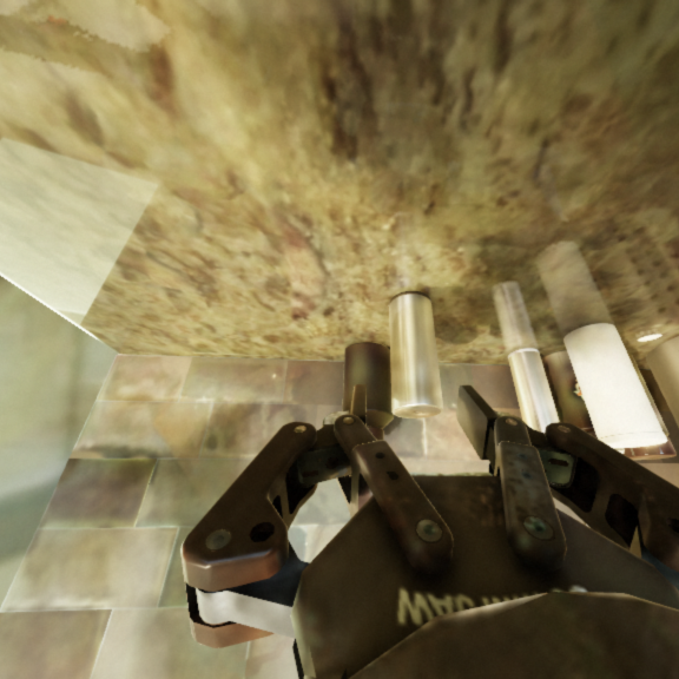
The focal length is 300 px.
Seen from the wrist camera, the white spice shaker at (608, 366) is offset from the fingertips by 157 millimeters to the right.
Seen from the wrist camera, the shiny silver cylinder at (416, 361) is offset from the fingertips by 4 millimeters to the right.
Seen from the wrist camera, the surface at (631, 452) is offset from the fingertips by 201 millimeters to the right.
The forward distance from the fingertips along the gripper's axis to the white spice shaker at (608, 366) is 51 millimeters.
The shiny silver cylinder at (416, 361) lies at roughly 177 millimeters from the camera.
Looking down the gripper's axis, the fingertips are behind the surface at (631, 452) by 61 millimeters.
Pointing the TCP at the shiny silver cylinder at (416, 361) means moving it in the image up.
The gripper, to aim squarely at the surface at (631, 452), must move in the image down.
